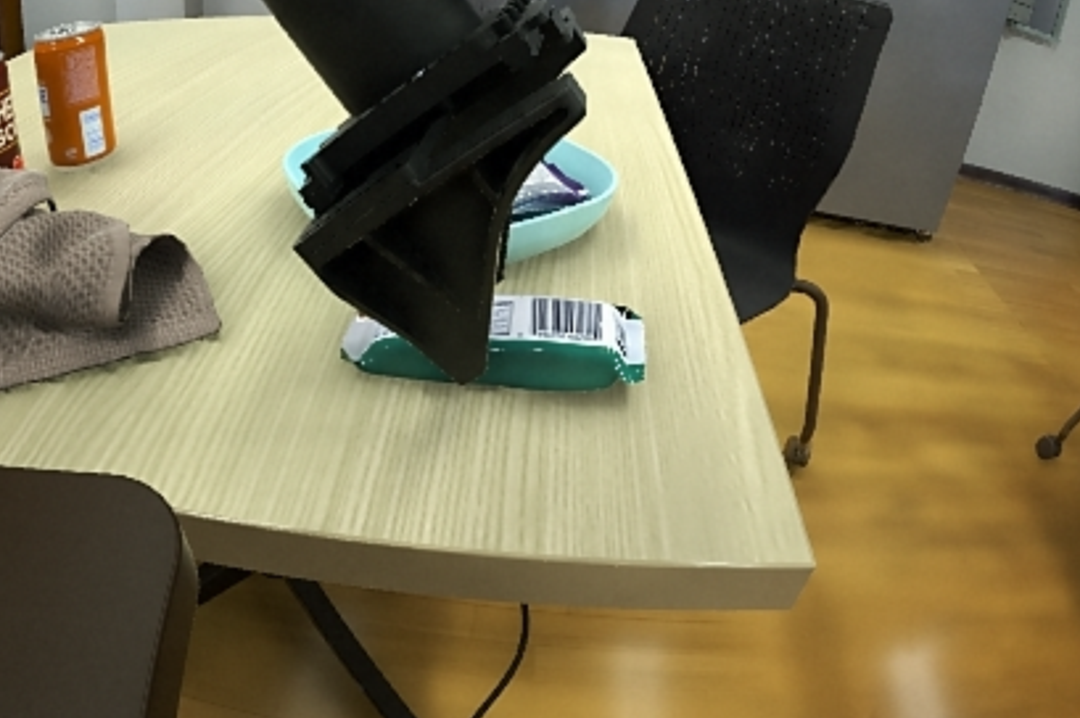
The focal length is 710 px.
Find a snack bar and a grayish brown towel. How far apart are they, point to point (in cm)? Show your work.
Snack bar: pixel (600, 333), depth ≈ 28.7 cm
Grayish brown towel: pixel (1, 315), depth ≈ 23.6 cm
Gap across the image ≈ 27.2 cm
Depth gap = 28.7 − 23.6 = 5.1 cm
Total distance = √(gap across the image² + depth gap²) = √(27.2² + 5.1²) = 27.7 cm
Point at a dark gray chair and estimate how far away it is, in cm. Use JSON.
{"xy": [769, 225], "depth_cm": 108.3}
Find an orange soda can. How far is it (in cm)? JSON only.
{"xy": [85, 122], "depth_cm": 39.5}
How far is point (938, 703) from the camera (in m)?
0.896
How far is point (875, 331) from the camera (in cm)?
175.5
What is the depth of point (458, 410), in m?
0.273
